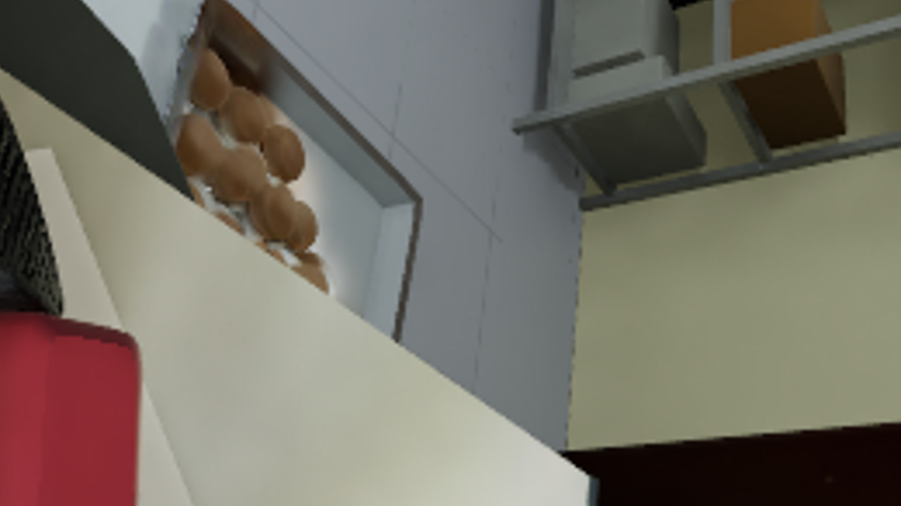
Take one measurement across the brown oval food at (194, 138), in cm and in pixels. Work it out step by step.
True size ≈ 10.0 cm
Edges: (183, 114), (214, 178)
Size in the image = √((214 − 183)² + (178 − 114)²) = 71 px
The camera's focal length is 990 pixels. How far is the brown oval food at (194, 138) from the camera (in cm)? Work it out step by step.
Distance from the camera = focal length × true size / size in the image = 990 × 10.0 / 71 = 139.4 cm
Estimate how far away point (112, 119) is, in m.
0.301
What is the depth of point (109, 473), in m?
0.161
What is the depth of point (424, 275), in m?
2.063
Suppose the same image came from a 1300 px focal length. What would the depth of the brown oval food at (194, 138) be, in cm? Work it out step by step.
Distance from the camera = focal length × true size / size in the image = 1300 × 10.0 / 71 = 183.1 cm
